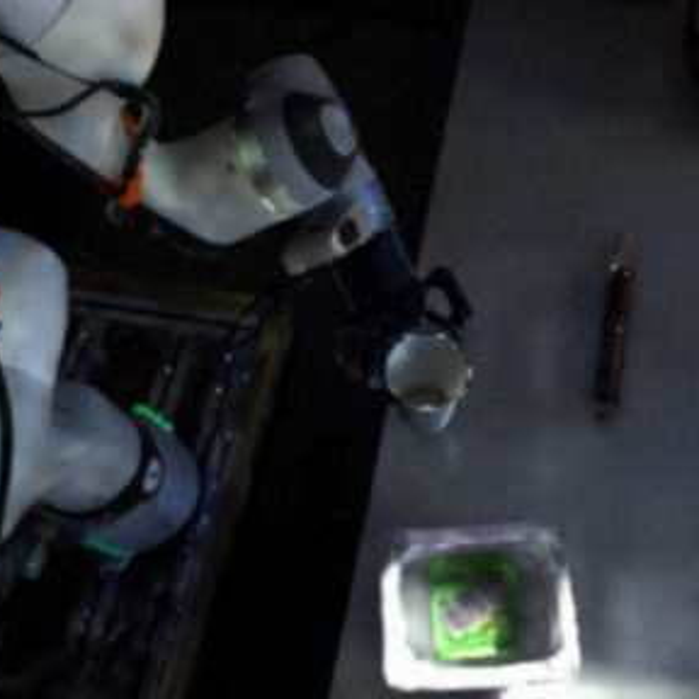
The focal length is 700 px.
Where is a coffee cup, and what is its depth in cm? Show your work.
Position in the image: (423, 357)
Opposite edges: (400, 416), (445, 337)
Size in pixels = √((445 − 400)² + (416 − 337)²) = 91 px
Real size ≈ 9.7 cm
Distance from the camera = focal length × real size / size in pixels = 700 × 9.7 / 91 = 74.6 cm
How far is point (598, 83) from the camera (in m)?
1.06
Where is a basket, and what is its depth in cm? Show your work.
Position in the image: (408, 605)
Opposite edges: (381, 613), (572, 600)
Size in pixels = √((572 − 381)² + (613 − 600)²) = 191 px
Real size ≈ 18.4 cm
Distance from the camera = focal length × real size / size in pixels = 700 × 18.4 / 191 = 67.4 cm
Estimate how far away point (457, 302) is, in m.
0.73
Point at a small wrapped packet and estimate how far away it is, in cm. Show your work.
Position in the image: (484, 603)
Opposite edges: (445, 626), (505, 585)
Size in pixels = √((505 − 445)² + (626 − 585)²) = 73 px
Real size ≈ 7.4 cm
Distance from the camera = focal length × real size / size in pixels = 700 × 7.4 / 73 = 71.0 cm
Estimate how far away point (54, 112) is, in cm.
36.6
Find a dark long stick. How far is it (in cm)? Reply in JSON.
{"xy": [612, 321], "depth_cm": 87.5}
